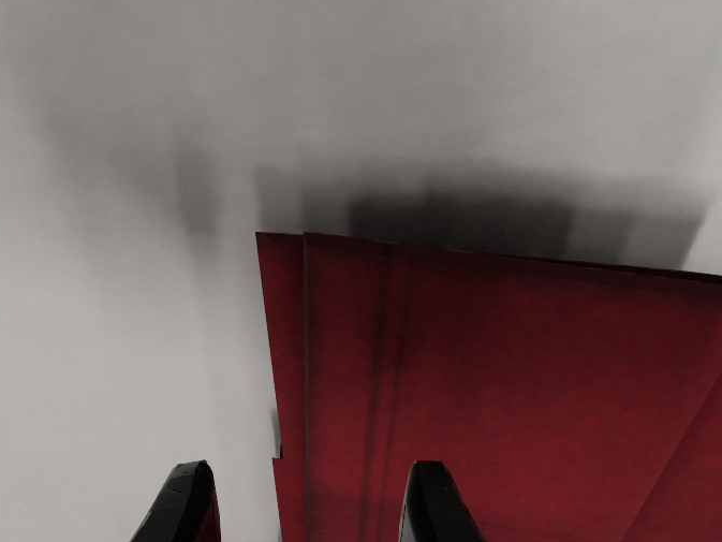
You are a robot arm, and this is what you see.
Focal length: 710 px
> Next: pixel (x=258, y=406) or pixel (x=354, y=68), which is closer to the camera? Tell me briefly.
Pixel (x=354, y=68) is nearer.
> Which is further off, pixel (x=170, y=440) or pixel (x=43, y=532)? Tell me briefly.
Pixel (x=43, y=532) is the farther one.
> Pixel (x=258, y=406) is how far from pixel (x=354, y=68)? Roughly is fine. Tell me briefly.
Close to 0.10 meters.
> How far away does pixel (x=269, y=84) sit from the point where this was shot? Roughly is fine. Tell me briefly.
Depth: 0.13 meters.
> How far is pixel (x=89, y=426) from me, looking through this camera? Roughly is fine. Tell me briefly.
Roughly 0.20 meters from the viewpoint.
